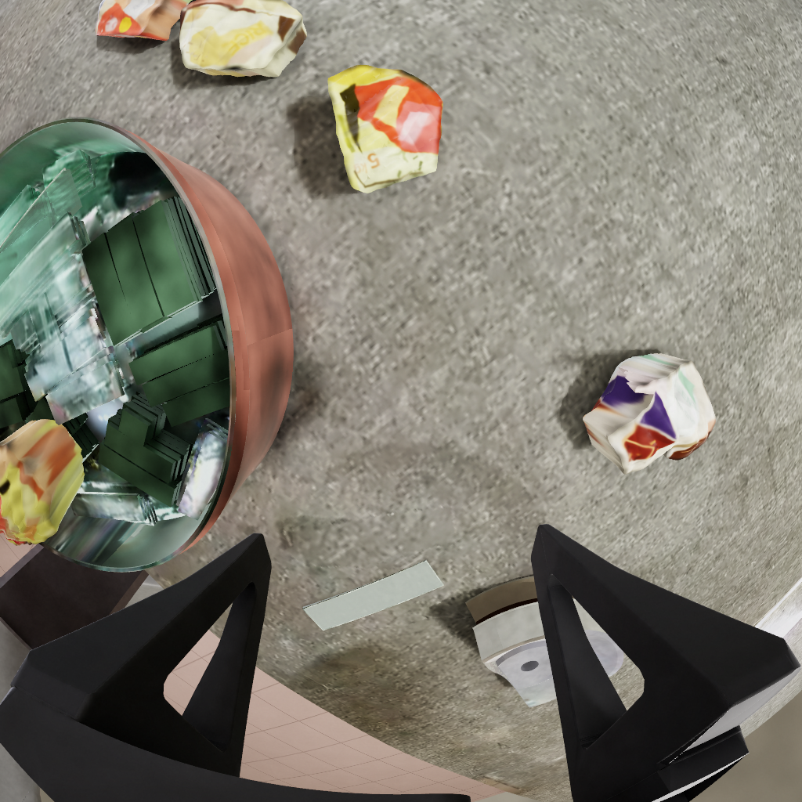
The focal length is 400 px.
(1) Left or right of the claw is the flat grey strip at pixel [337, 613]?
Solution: For alignment with the flat grey strip, the direction of travel is left.
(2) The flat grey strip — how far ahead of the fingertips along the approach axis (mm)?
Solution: Along the gripper's pointing direction, the flat grey strip lies ahead of the fingertips by 86 millimeters.
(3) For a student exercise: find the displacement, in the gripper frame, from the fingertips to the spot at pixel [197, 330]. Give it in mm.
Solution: My fingers reach the spot at pixel [197, 330] once I move 86 millimeters to the left, 48 millimeters up and 72 millimeters forward.
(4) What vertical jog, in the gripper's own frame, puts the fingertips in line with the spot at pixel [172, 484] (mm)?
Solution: The up/down move of the end effector in its own frame that lines it up with the spot at pixel [172, 484] is 25 millimeters down.
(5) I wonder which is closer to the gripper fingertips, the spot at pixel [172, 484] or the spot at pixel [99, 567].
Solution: If you compare the spot at pixel [172, 484] and the spot at pixel [99, 567], the one nearest the gripper jaws is the spot at pixel [172, 484].
